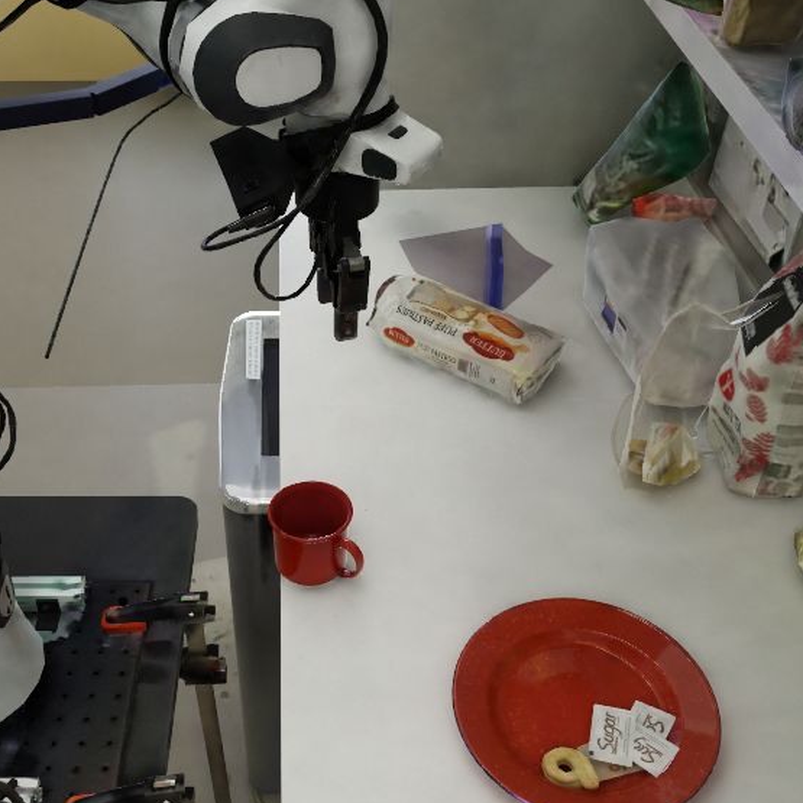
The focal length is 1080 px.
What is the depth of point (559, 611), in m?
1.142
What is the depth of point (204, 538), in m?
2.455
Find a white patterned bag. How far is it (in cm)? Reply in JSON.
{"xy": [784, 400], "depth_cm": 121.5}
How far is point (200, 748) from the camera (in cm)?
203.9
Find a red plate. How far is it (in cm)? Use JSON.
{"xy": [501, 687], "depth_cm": 108.4}
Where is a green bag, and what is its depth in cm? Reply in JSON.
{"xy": [669, 138], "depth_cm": 159.6}
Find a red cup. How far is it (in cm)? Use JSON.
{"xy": [303, 540], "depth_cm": 112.9}
